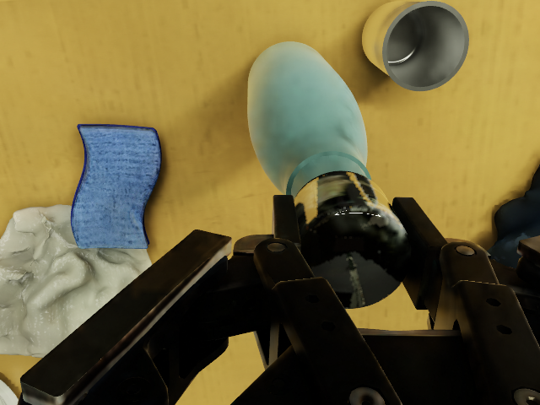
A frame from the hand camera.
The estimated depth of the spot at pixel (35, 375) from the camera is 76 mm.
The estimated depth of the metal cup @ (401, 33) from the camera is 391 mm.
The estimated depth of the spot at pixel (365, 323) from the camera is 518 mm.
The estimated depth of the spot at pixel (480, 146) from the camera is 438 mm.
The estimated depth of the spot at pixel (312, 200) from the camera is 156 mm.
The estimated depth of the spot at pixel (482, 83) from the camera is 414 mm.
